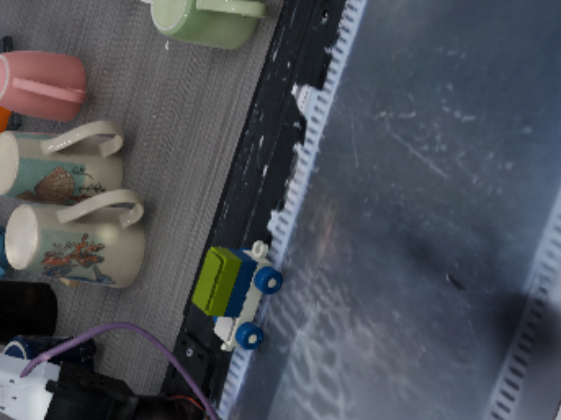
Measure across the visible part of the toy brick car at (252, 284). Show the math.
Physical span ~ 12.3 cm
Edge pixels: (230, 351), (266, 245)
Span in the image = sqrt((266 - 230)**2 + (351 - 245)**2) = 112 px
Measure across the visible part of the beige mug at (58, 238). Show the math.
Physical span ~ 16.0 cm
Edge pixels: (5, 238), (145, 238)
Span in the image = 145 - 5 = 140 px
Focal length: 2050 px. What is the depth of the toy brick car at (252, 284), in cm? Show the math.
Depth = focal length * physical span / span in the image = 2050 * 12.3 / 112 = 225.1 cm
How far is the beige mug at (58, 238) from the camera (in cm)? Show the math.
Depth = focal length * physical span / span in the image = 2050 * 16.0 / 140 = 234.3 cm
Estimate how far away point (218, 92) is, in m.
2.252
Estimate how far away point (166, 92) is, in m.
2.344
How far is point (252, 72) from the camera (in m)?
2.198
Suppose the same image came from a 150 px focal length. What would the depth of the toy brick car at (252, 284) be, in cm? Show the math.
Depth = focal length * physical span / span in the image = 150 * 12.3 / 112 = 16.5 cm
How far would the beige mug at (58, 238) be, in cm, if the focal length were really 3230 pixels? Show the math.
Depth = focal length * physical span / span in the image = 3230 * 16.0 / 140 = 369.1 cm
